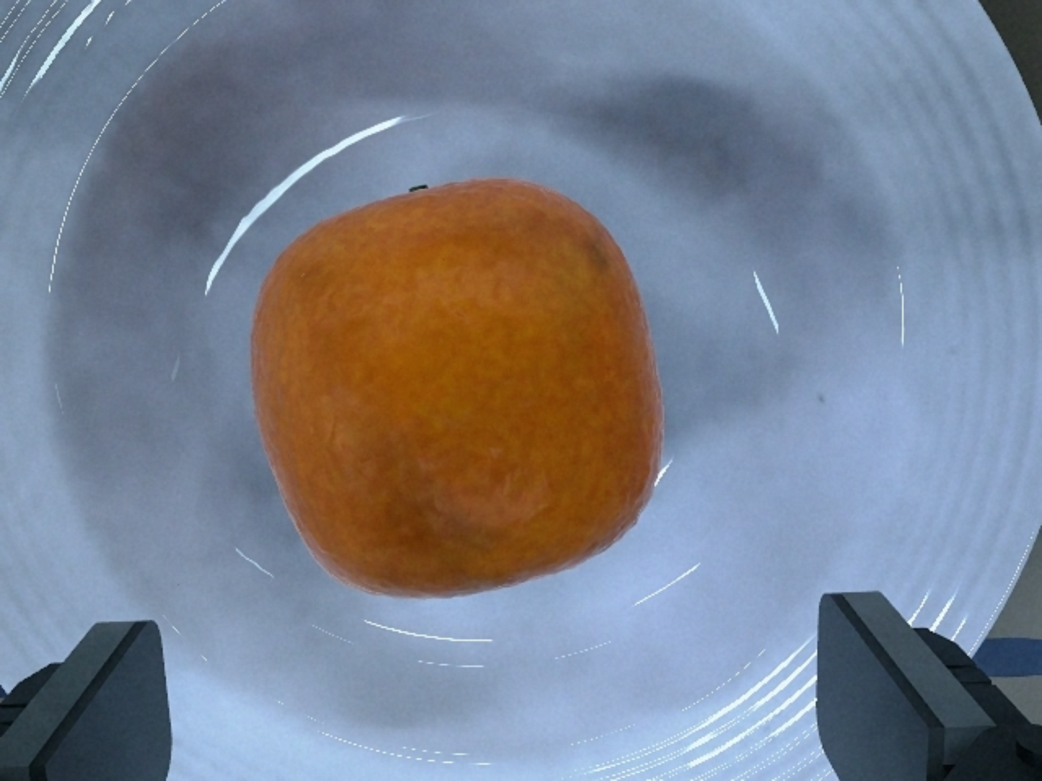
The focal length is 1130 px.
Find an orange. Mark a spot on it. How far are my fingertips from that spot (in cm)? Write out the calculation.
Where the fingertips would meet: pixel (493, 654), depth ≈ 15.3 cm
Orange: pixel (456, 417), depth ≈ 17.0 cm
Ahead = object depth - fingertip depth = 17.0 - 15.3 = 1.7 cm
Right of the fingertips ≈ -0.6 cm
Down from the fingertips ≈ -3.2 cm
Distance = √(ahead² + right² + down²) = √(1.7² + (-0.6)² + (-3.2)²) = 3.7 cm
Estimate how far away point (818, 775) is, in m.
0.23
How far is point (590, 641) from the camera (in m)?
0.24
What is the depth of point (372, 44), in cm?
21.7
